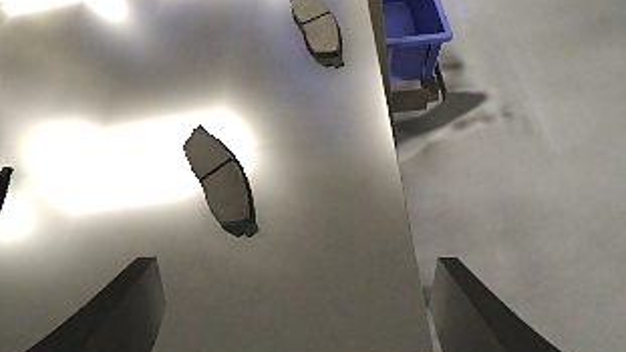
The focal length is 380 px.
Operator: Please report the distance between the lens and pixel <230, 190>. Measure in cm. No need to be exact.
Robot: approximately 29 centimeters
Operator: Give me the side offset to pixel <230, 190>, measured from the fingertips. Measure in cm. No need to be exact.
Robot: left: 6 centimeters
